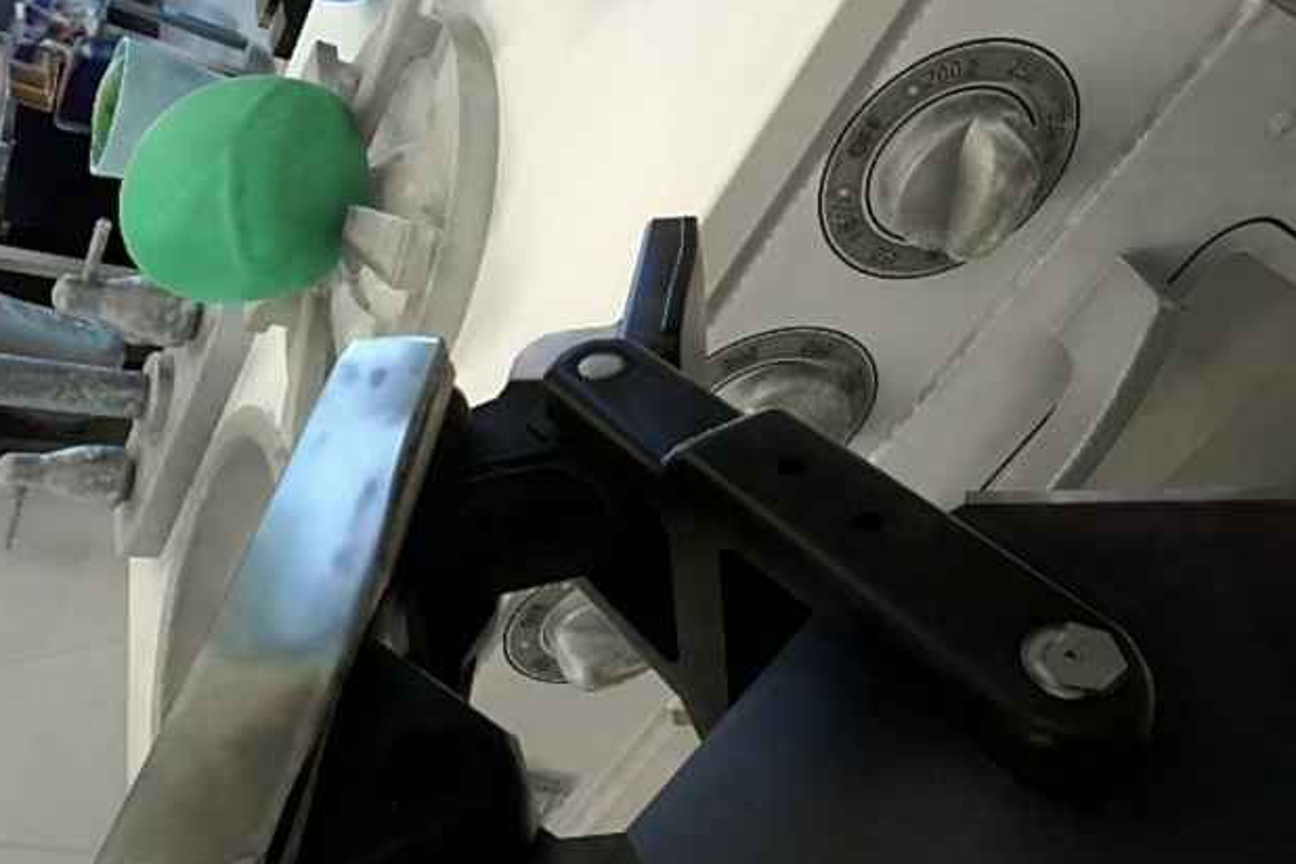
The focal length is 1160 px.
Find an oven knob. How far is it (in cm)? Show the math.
Pixel: (967, 206)
Opposite edges: (903, 236), (1025, 115)
Apparent size = √((1025 − 903)² + (236 − 115)²) = 172 px
Real size ≈ 3.3 cm
Depth = focal length × real size / apparent size = 1160 × 3.3 / 172 = 22.3 cm
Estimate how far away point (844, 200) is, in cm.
23.2
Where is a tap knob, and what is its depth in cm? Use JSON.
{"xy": [147, 321], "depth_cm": 44.6}
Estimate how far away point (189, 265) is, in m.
0.290
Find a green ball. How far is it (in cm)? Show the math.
Pixel: (235, 229)
Opposite edges: (244, 75), (244, 301)
Apparent size = 301 − 75 = 226 px
Real size ≈ 5.9 cm
Depth = focal length × real size / apparent size = 1160 × 5.9 / 226 = 30.3 cm
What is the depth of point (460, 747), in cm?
7.4
